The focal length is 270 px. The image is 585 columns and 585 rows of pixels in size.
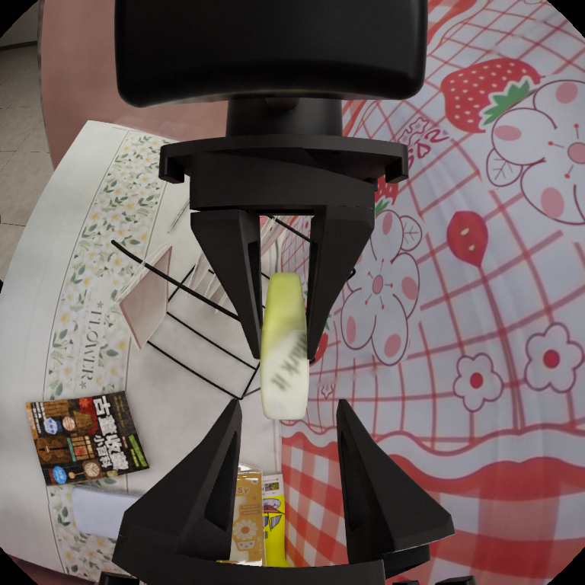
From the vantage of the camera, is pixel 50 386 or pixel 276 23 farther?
pixel 50 386

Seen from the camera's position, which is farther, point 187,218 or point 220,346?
point 187,218

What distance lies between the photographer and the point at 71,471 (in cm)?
25.2

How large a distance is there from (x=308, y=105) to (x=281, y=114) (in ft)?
0.04

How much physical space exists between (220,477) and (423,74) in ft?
0.46

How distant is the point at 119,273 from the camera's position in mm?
437

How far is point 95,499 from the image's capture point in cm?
24.4

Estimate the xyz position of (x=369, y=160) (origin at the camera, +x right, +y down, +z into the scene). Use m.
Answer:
(0.032, -0.055, 0.098)

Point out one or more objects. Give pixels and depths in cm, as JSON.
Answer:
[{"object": "yellow book", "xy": [272, 519], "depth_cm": 36.7}, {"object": "yellow highlighter", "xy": [279, 362], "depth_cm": 13.3}, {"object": "flat rectangular packet", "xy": [151, 308], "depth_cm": 30.2}]

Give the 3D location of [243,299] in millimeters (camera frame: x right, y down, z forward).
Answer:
(-21, 3, 112)

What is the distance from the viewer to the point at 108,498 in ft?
0.84

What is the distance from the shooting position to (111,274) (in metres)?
0.43

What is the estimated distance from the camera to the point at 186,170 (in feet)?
0.37

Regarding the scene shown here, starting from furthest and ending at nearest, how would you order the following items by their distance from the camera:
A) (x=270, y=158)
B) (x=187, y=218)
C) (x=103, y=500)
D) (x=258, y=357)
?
(x=187, y=218) > (x=103, y=500) > (x=258, y=357) > (x=270, y=158)

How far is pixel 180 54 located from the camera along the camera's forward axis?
20 millimetres

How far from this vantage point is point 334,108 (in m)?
0.10

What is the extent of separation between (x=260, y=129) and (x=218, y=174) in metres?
0.03

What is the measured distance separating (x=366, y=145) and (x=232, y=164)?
5.0 cm
